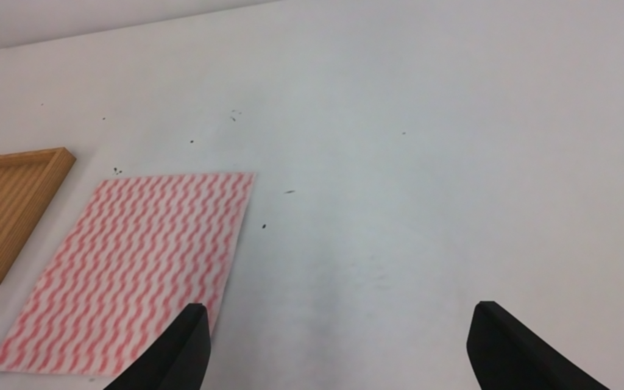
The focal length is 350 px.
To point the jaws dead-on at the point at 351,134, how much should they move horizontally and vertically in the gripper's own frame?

3.9 centimeters right / 2.0 centimeters down

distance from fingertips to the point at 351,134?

~34.3 centimeters

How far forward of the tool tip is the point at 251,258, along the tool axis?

~20.9 centimeters

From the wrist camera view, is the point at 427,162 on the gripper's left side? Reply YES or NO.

NO

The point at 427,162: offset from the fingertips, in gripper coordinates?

11.8 centimeters right / 3.6 centimeters down / 27.9 centimeters forward

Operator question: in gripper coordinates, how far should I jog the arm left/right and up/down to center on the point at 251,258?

7.1 centimeters left / 11.5 centimeters down

